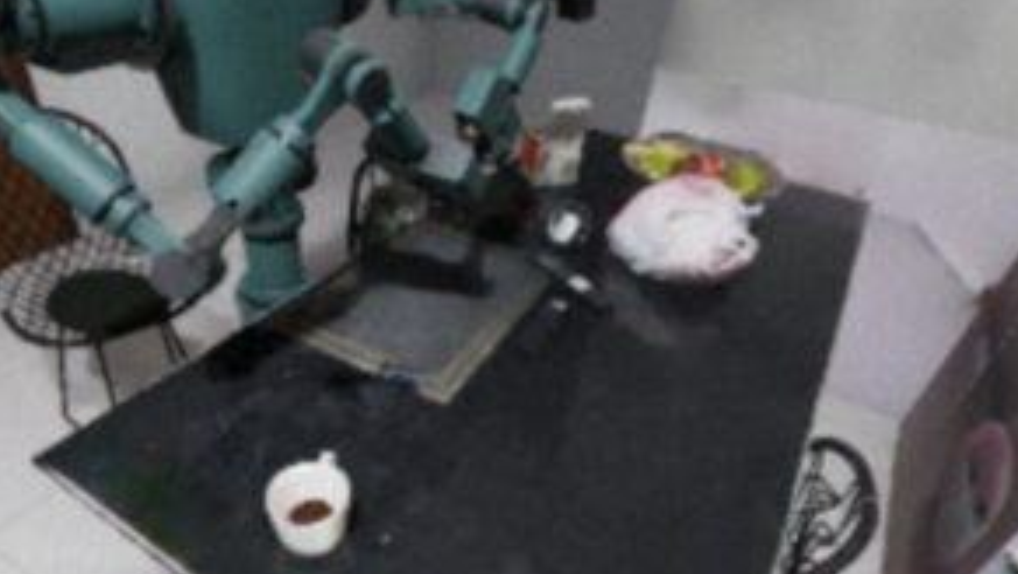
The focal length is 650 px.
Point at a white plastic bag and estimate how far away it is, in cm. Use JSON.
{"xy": [659, 225], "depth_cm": 114.6}
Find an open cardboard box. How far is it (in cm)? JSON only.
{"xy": [557, 148], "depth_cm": 146.4}
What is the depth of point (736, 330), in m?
1.088
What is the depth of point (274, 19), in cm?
88.8
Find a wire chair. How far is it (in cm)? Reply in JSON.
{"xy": [82, 292], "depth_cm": 162.7}
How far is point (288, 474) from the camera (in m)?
0.714
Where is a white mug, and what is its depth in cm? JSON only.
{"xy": [295, 516], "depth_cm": 72.7}
